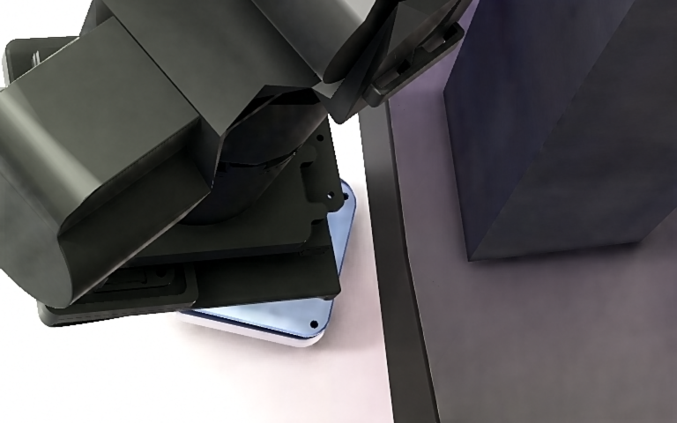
Measured from the camera, the farther of the spot at pixel [311, 105] and the square case located at [225, 324] is the square case located at [225, 324].
The distance between the lens and the spot at pixel [264, 346] is 84.0 centimetres.
Looking through the camera, the spot at pixel [304, 147] is about 66.1 centimetres away.
From where the picture was taken, the spot at pixel [163, 302] is about 64.6 centimetres away.
Relative to the camera, the spot at pixel [453, 218] sits at a depth of 160.7 centimetres.
The spot at pixel [549, 133] sits 120.1 centimetres from the camera.
distance from the square case located at [225, 324] to the spot at pixel [549, 133] is roughly 42.9 centimetres
